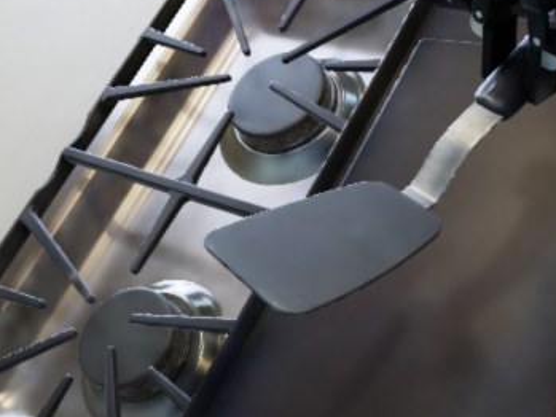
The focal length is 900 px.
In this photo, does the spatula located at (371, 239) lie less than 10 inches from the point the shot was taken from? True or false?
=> False.
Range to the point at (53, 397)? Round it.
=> 25 inches.
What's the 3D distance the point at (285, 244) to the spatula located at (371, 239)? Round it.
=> 2 inches.
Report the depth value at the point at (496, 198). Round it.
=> 22 inches.
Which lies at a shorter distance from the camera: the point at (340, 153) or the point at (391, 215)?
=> The point at (391, 215).
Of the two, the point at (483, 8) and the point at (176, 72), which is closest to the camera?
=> The point at (483, 8).
